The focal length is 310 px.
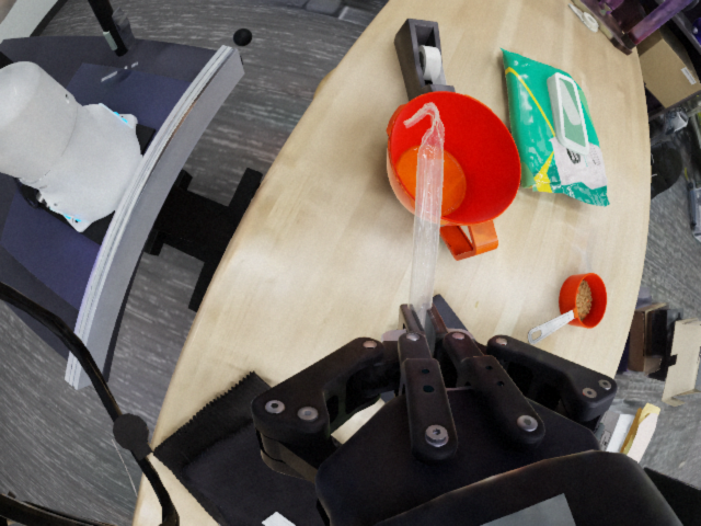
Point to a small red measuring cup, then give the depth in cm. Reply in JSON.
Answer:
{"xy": [574, 309], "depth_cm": 31.1}

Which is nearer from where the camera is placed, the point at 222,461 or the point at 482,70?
the point at 222,461

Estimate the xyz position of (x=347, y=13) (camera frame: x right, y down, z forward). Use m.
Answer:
(-0.016, -1.488, 1.421)

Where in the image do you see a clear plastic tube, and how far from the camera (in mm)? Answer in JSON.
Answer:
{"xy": [432, 218], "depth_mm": 137}

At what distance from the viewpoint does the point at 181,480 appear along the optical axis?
267mm

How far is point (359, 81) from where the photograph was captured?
0.340 meters

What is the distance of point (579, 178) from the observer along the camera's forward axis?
0.326m

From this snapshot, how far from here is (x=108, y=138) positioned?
0.275m

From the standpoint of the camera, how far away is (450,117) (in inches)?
11.81

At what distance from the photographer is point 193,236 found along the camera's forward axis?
2.629 ft

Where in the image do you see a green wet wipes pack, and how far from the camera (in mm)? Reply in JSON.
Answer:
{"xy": [544, 119], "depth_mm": 326}

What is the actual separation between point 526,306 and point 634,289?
270 millimetres

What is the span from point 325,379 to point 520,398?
6.1 centimetres

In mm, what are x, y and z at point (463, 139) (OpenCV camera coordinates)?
(130, -142, 319)

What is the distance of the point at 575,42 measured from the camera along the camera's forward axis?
405mm

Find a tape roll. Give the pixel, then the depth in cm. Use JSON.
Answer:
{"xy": [429, 59], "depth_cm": 29.1}

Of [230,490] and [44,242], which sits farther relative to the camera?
[44,242]

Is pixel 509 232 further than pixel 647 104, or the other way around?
pixel 647 104

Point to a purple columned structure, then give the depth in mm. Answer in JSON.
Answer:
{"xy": [624, 47], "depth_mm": 413}

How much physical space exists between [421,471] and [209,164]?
146.9 cm

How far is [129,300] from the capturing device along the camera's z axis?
3.869 ft

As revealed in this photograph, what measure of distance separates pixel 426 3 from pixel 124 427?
0.591 m
